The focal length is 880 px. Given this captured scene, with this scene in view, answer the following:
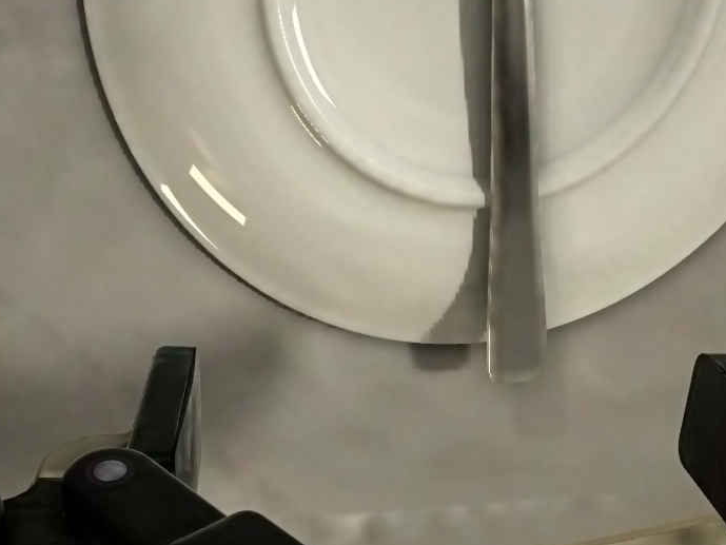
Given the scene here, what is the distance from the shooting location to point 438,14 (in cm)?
21.1

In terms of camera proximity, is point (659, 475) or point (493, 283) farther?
point (659, 475)

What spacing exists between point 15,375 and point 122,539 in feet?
0.57

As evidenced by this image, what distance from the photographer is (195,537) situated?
0.09 meters

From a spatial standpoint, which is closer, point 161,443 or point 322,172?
point 161,443

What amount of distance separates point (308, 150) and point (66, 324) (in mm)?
90

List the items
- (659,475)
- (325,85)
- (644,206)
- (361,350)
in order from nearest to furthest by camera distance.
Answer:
(325,85) → (644,206) → (361,350) → (659,475)

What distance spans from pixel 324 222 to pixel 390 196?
0.02 m

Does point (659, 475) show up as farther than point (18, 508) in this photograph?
Yes

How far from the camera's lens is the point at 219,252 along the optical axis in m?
0.24

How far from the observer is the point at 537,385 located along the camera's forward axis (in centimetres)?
26.7

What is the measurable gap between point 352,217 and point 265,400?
6.8 cm

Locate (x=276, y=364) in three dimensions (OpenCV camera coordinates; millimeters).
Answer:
(-25, 27, 257)

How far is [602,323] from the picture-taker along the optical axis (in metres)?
0.26

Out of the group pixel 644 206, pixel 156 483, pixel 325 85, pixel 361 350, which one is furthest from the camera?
pixel 361 350

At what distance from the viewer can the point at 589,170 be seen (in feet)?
0.73

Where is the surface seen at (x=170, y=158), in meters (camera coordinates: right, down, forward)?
(-0.050, -0.030, 0.227)

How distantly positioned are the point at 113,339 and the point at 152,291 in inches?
0.75

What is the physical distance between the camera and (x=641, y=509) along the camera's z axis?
28.3 centimetres

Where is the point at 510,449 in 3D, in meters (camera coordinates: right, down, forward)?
(0.045, 0.055, 0.273)

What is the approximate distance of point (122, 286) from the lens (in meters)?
0.25

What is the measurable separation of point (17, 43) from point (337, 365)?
0.12 metres

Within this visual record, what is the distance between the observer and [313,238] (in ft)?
0.75
